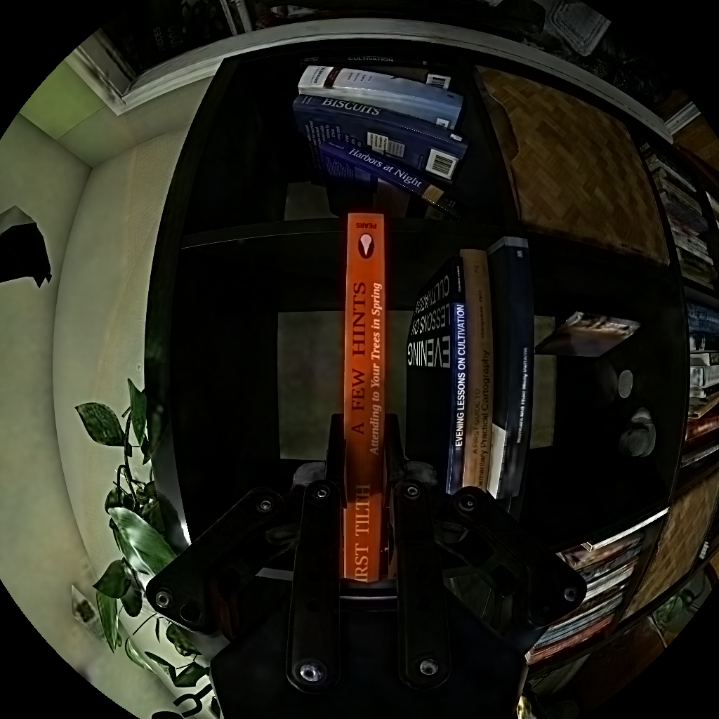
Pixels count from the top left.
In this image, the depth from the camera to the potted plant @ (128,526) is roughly 8 inches.
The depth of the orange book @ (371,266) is 5 inches.
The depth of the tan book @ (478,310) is 10 inches.
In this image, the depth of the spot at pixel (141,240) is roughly 26 inches.
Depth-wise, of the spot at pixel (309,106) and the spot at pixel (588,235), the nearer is the spot at pixel (588,235).
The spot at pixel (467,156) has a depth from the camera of 12 inches.
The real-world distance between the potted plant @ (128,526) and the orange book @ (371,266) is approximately 14 inches.
